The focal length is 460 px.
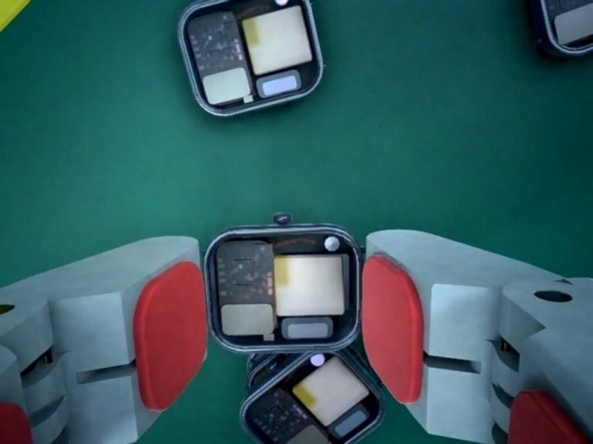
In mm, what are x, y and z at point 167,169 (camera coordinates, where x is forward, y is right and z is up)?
(170, -47, 19)

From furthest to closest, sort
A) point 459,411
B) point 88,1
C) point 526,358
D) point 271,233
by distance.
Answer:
point 88,1
point 271,233
point 459,411
point 526,358

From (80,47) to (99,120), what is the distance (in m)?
0.025

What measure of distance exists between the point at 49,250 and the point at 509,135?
0.178 metres

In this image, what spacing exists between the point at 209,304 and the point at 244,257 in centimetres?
1.7

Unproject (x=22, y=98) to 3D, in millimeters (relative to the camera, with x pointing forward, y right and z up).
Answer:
(164, -98, 44)

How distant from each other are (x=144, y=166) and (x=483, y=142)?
0.410ft

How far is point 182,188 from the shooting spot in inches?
6.75

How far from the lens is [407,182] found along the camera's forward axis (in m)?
0.171

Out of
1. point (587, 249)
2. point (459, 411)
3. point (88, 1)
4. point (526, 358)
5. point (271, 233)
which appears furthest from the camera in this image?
point (587, 249)

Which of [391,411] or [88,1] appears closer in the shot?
[88,1]

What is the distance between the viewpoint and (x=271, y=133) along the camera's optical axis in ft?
0.549

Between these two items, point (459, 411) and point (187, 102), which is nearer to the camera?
point (459, 411)

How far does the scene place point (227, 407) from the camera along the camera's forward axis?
0.192 metres

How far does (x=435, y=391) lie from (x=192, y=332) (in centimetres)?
6.0

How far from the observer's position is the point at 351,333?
0.132 meters

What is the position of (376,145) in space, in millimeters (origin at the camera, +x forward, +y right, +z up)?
(168, 29, 28)

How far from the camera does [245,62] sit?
0.154 m

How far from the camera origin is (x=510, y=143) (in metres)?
0.168

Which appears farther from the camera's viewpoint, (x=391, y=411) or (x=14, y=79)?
(x=391, y=411)

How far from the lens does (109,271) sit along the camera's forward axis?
104 mm

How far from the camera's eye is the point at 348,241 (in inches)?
4.95
